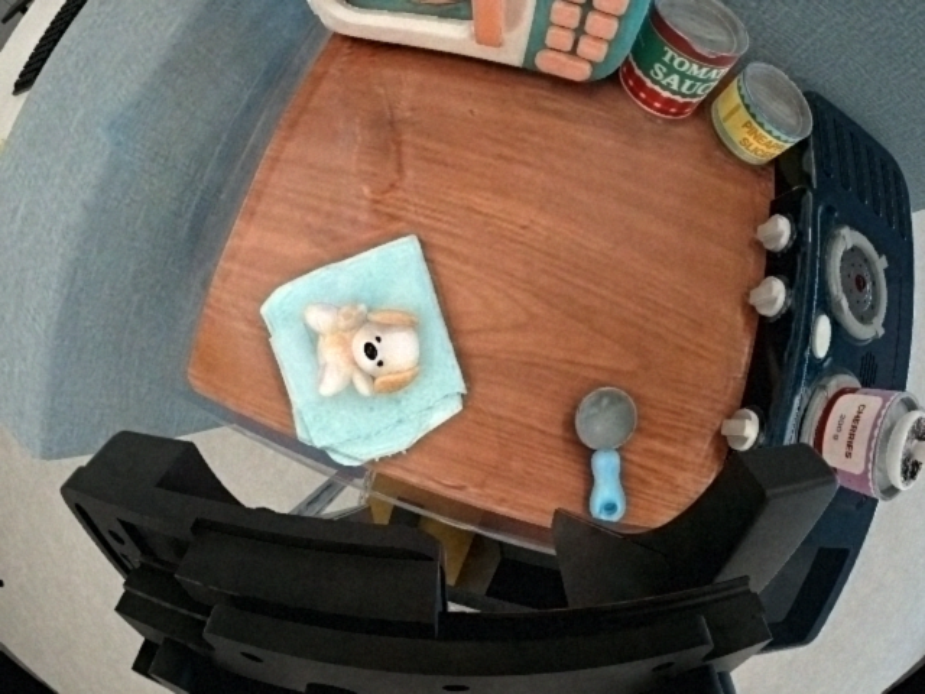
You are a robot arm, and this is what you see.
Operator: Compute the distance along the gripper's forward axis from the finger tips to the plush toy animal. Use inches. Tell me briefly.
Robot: Approx. 3.3 in.
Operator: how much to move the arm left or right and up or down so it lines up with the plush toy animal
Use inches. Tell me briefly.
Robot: Slide 1.6 in to the left and 1.7 in up.
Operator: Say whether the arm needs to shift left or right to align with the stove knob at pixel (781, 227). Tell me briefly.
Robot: Going by the photo, right.
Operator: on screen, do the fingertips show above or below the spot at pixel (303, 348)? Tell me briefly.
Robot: In the image, the fingertips are below the spot at pixel (303, 348).
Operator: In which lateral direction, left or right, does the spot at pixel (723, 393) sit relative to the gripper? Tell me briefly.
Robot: The spot at pixel (723, 393)? right.
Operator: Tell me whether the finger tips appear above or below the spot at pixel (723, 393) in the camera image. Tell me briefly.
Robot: The finger tips appear below the spot at pixel (723, 393) in the camera image.
